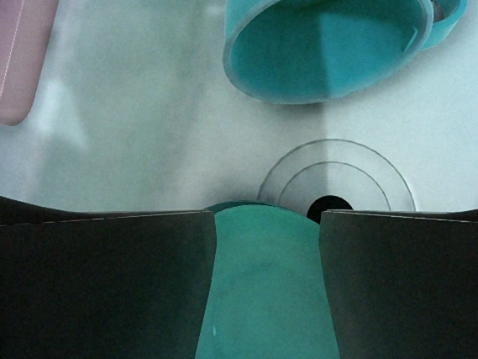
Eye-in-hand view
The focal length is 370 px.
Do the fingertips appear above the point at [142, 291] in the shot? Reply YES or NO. YES.
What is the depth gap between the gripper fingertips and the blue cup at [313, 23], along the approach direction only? About 71 mm.
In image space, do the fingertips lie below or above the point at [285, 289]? Above.
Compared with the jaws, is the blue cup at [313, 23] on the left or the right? Right.
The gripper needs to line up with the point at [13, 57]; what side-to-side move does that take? 76 mm to the left.
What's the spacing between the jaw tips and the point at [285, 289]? About 47 mm.
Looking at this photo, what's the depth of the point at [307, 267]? About 129 mm.
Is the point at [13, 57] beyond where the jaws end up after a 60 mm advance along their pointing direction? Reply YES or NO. NO.
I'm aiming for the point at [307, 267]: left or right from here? Right.
